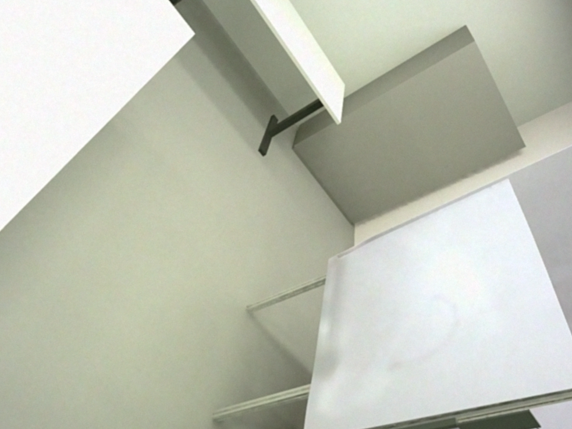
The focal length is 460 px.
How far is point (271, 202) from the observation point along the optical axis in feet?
11.948

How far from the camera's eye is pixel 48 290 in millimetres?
1833

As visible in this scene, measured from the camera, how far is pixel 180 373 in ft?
7.225

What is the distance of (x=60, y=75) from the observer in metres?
1.360

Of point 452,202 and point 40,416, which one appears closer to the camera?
point 40,416

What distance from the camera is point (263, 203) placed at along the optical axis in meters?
3.528

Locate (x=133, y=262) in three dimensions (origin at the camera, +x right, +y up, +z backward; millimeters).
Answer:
(-752, -236, -2250)

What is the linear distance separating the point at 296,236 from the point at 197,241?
1.209 meters

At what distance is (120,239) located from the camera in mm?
2239

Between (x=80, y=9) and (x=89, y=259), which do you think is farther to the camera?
(x=89, y=259)

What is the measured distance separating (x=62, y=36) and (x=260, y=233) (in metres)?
2.079

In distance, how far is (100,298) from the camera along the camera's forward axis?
6.613 feet

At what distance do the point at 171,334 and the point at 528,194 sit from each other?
6.021ft

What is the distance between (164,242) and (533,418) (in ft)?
6.125

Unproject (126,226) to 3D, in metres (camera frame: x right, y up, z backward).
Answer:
(-0.806, -0.062, -2.306)

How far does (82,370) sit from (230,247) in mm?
1284

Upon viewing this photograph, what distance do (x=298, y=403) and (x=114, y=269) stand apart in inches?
57.91

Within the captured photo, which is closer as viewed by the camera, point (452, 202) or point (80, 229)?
point (80, 229)

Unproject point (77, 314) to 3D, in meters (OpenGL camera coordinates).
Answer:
(-0.867, -0.416, -1.893)

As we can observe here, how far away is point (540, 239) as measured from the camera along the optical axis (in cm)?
225.5

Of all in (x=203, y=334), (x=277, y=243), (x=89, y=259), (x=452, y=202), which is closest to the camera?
(x=89, y=259)

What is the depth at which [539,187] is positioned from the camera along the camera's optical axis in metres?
2.101

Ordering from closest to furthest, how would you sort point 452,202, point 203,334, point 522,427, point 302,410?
1. point 522,427
2. point 452,202
3. point 203,334
4. point 302,410
